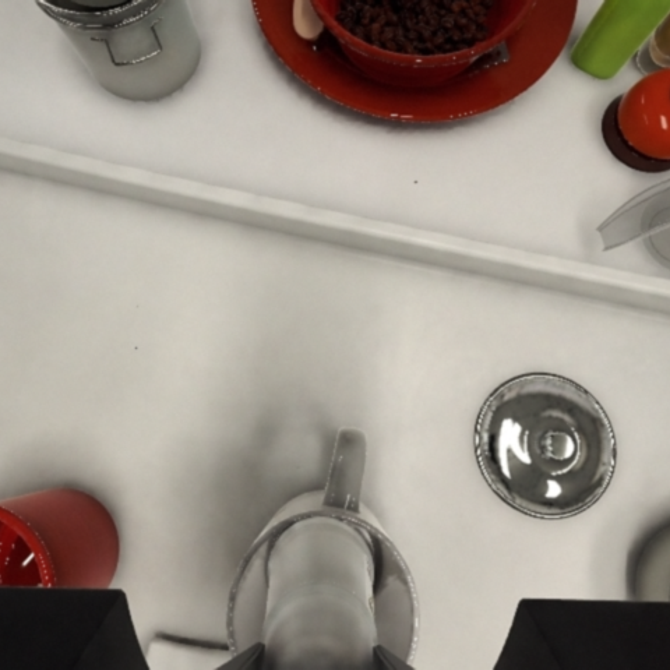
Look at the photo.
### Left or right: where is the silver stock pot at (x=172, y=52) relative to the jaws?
left

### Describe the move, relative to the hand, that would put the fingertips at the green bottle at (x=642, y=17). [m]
right 0.218; up 0.270; forward 0.228

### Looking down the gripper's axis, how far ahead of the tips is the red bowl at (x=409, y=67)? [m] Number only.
0.221

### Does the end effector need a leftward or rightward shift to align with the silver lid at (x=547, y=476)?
right

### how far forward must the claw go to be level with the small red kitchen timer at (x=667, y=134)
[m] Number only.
0.218

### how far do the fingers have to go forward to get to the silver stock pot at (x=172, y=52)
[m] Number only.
0.242

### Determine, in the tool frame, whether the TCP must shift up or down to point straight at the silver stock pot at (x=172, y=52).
up

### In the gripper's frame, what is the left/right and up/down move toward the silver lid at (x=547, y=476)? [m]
right 0.143; down 0.023

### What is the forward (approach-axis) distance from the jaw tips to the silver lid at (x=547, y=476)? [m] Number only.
0.135

